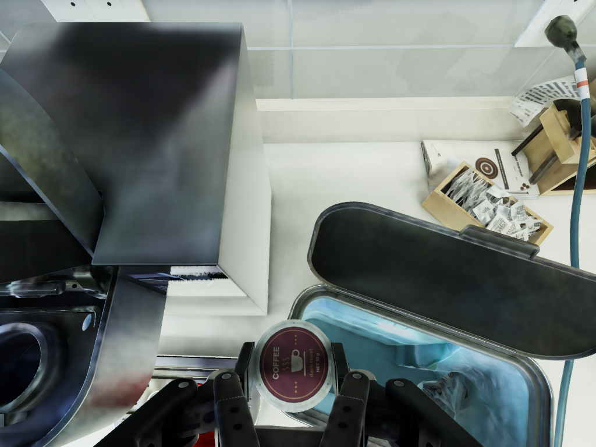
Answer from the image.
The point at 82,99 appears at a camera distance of 24 cm.
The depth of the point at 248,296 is 30 cm.
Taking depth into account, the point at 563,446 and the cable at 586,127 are 44 cm apart.
